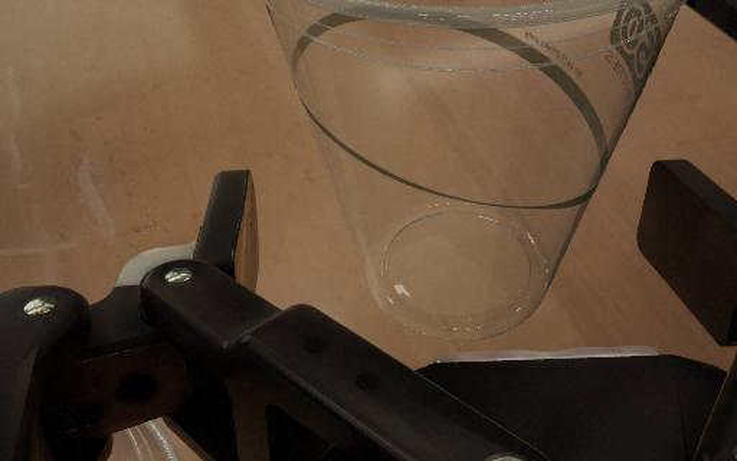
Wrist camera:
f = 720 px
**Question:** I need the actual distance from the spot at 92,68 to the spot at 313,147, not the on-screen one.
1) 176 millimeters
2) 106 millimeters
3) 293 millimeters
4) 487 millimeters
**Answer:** 2) 106 millimeters

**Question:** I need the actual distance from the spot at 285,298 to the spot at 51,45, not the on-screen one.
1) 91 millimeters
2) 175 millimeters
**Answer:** 2) 175 millimeters

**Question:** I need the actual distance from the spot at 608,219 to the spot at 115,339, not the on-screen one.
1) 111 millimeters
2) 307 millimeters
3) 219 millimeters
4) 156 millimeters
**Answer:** 4) 156 millimeters

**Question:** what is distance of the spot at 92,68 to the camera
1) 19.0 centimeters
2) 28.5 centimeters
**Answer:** 2) 28.5 centimeters

